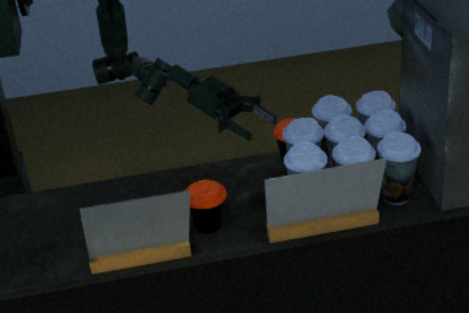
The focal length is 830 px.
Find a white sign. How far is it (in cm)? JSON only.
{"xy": [118, 225], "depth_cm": 168.3}
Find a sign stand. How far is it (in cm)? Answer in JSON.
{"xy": [335, 211], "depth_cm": 177.0}
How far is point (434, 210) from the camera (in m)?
1.819
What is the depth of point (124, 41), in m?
2.350
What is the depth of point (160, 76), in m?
2.177
